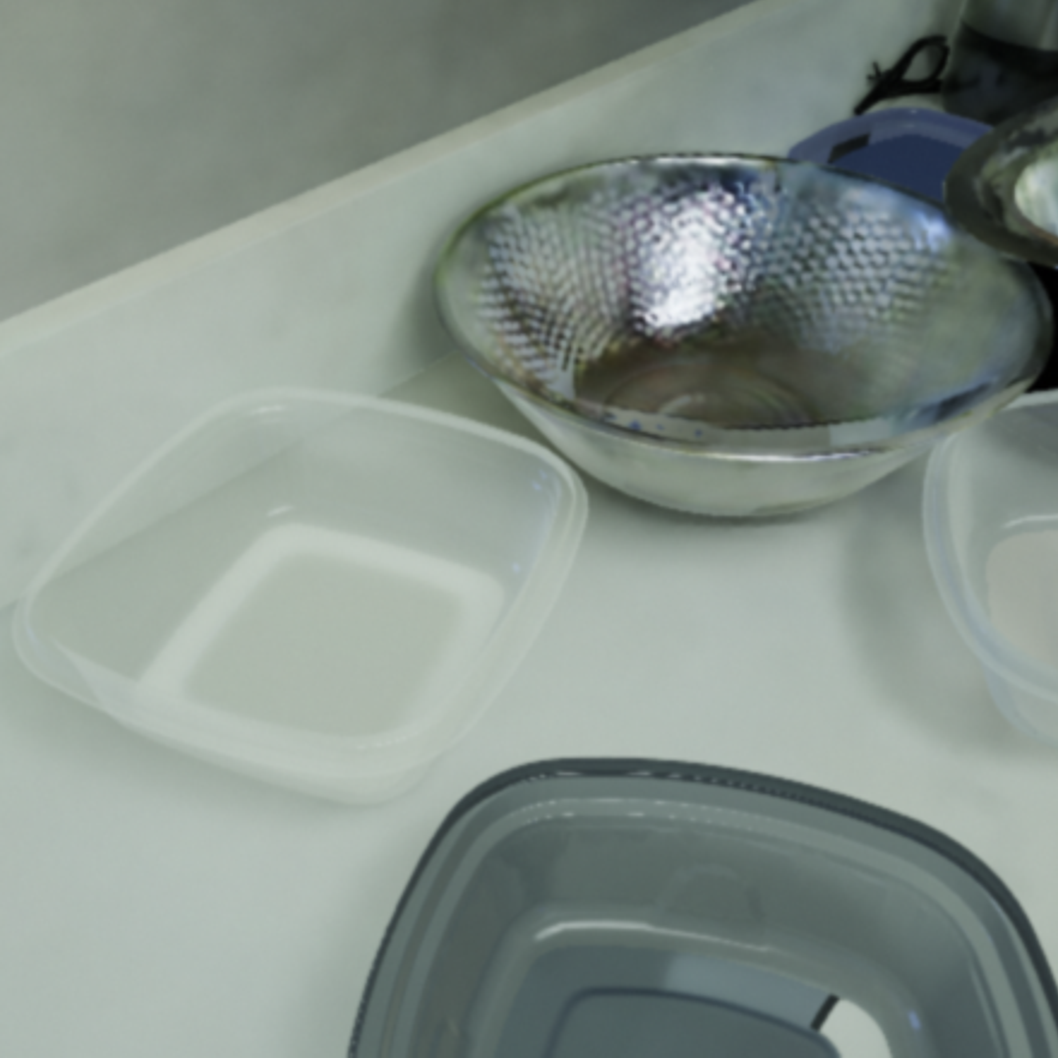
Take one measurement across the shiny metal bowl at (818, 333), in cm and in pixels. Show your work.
Physical size ≈ 24.5 cm
Edges: (446, 333), (1052, 333)
Apparent size = 1052 - 446 = 606 px
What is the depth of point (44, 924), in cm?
40.1
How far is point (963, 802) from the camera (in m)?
0.432
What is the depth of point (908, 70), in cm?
90.7
